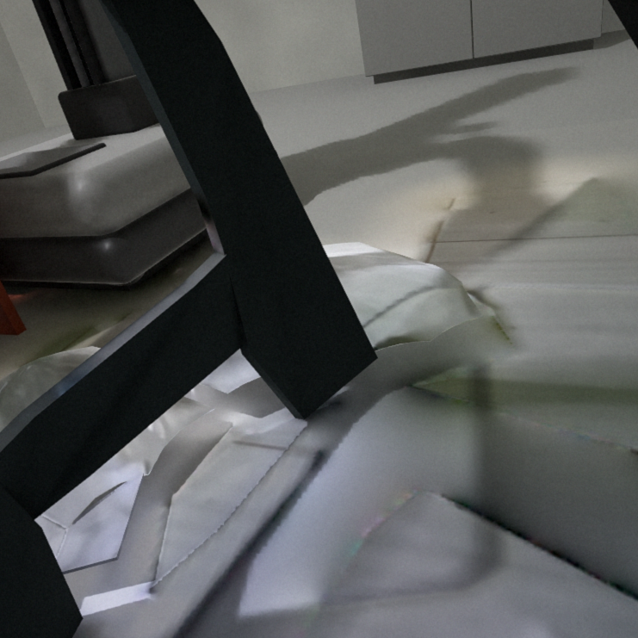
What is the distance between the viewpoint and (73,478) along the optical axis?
338 millimetres

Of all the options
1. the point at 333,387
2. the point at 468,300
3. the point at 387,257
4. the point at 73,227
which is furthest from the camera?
the point at 73,227

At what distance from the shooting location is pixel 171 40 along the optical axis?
37.7cm

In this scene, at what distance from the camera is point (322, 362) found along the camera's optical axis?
48.8 centimetres

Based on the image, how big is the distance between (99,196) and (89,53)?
36.0 cm

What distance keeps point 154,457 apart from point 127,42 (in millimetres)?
312

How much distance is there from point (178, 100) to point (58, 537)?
1.080 ft

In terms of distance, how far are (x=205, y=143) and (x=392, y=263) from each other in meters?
0.299

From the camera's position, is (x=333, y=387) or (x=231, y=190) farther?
(x=333, y=387)

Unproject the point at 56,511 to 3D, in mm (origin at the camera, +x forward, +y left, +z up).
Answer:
(403, 199, -145)

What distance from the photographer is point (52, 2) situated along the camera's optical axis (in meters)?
0.866

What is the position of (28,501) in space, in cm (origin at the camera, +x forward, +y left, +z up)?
(31.6, 17.2, -10.8)

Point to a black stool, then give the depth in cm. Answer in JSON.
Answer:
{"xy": [254, 310], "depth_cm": 44.6}

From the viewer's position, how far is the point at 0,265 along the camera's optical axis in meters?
0.818

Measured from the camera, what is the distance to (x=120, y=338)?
1.162 ft

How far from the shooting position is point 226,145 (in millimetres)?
419

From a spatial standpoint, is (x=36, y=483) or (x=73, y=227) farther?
(x=73, y=227)

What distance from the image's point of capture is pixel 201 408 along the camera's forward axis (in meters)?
0.496
